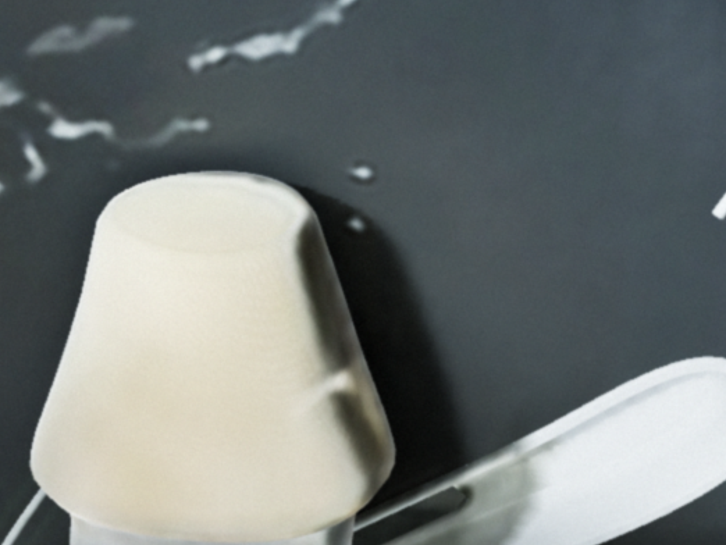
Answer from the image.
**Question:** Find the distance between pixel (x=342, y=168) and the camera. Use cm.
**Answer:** It's roughly 20.2 cm from the lens.

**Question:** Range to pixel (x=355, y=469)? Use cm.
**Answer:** 18.6 cm, roughly.

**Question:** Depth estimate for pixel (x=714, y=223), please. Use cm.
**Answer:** Approximately 21.0 cm.

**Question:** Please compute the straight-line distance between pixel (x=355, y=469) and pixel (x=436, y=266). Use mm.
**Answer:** Somewhere around 38 mm.

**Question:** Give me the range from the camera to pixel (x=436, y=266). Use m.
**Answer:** 0.210 m from the camera.

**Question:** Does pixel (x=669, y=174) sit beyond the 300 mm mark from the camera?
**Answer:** no

